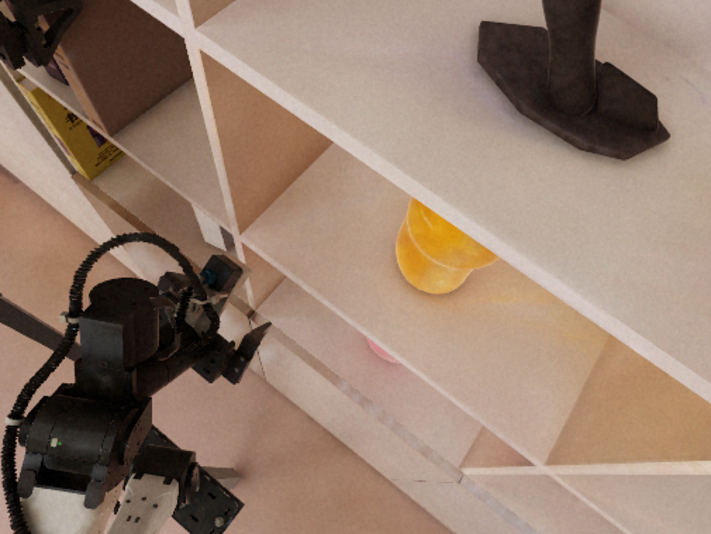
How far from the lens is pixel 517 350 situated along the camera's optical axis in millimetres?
660

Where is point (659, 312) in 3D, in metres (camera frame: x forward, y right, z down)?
(0.315, 0.201, 0.030)

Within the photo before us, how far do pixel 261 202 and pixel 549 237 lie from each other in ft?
1.43

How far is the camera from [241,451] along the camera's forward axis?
1563 mm

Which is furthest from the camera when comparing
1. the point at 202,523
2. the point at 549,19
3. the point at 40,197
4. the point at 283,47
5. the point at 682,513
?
the point at 40,197

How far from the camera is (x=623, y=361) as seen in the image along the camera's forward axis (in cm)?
59.6

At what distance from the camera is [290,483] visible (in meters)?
1.54

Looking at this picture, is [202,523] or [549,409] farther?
[202,523]

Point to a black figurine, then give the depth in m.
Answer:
(613, 113), 0.362 m

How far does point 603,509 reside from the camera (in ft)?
1.94

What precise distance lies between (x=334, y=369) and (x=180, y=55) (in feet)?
2.03

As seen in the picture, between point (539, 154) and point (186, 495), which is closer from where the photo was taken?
point (539, 154)

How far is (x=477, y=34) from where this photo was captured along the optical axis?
1.308 ft

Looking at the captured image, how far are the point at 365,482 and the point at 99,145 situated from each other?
4.129ft

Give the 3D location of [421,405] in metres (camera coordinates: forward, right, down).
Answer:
(0.951, 0.132, 0.275)

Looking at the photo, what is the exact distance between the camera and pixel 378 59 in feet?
1.22

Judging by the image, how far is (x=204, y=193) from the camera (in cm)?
69.6

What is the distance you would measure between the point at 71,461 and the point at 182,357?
0.459 feet
